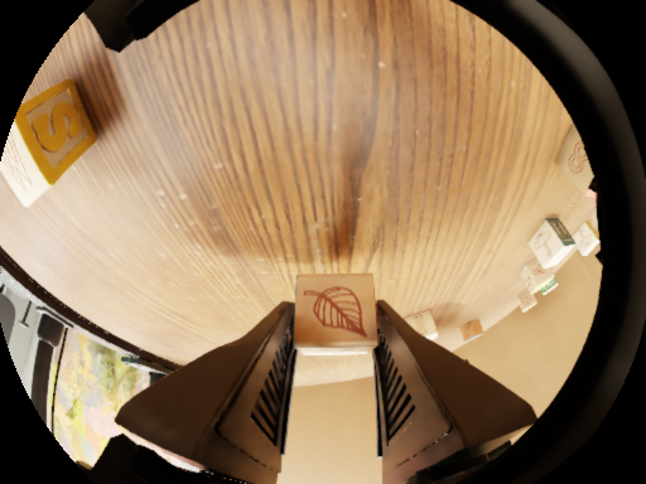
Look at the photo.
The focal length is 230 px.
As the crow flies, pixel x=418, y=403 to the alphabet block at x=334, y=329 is 4.1 cm.
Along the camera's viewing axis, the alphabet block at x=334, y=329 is 7.7 cm out.
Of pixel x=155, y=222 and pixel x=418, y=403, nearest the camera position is pixel x=418, y=403.
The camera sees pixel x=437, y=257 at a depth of 14.1 cm.
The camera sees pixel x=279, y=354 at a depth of 7.4 cm.
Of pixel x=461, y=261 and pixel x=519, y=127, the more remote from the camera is pixel x=461, y=261.
